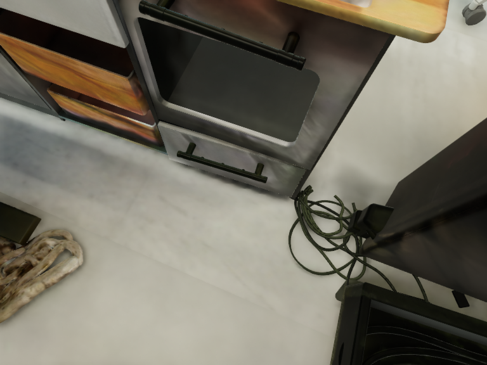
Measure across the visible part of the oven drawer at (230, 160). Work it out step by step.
True size ~ 32.9 cm
Edges: (162, 138), (297, 183)
Size in the image = sqrt((297 - 162)**2 + (183 - 138)**2) = 142 px
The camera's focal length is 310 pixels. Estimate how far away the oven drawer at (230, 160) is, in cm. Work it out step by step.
Depth = focal length * true size / size in the image = 310 * 32.9 / 142 = 71.8 cm
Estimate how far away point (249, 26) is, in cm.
38.2
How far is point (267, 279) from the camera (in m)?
0.752
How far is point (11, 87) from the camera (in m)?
0.804
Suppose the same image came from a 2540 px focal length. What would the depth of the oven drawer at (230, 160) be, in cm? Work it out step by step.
Depth = focal length * true size / size in the image = 2540 * 32.9 / 142 = 588.5 cm
